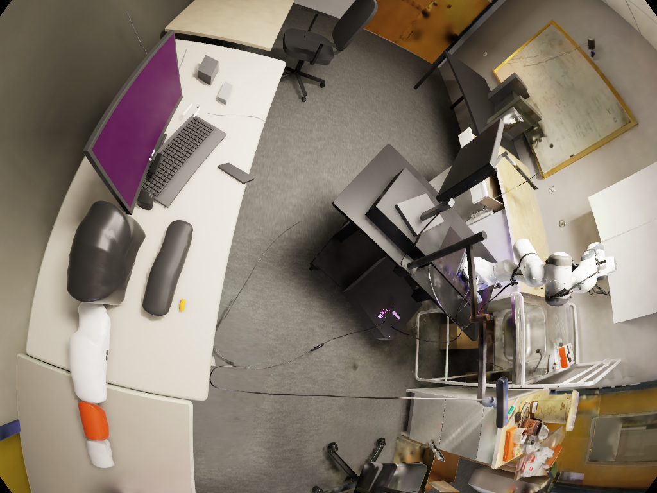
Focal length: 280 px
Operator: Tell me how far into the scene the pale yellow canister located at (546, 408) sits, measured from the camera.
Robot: About 1.051 m.
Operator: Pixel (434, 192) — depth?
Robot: About 1.533 m.
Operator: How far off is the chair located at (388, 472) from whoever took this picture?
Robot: About 1.188 m.
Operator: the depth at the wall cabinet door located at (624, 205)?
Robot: About 1.153 m.
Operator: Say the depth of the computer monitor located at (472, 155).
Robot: About 1.036 m.
